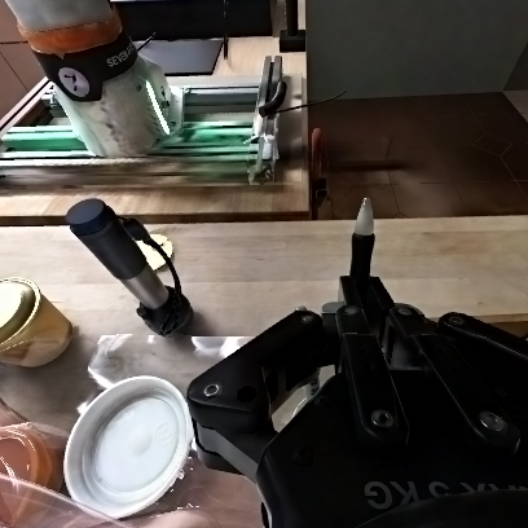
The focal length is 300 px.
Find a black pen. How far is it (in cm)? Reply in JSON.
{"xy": [364, 221], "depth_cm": 14.6}
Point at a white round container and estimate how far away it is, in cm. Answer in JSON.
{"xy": [131, 413], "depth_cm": 25.9}
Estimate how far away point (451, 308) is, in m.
0.308
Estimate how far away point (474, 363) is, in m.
0.119
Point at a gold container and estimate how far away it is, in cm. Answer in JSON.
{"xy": [20, 316], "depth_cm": 24.5}
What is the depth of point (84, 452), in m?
0.240
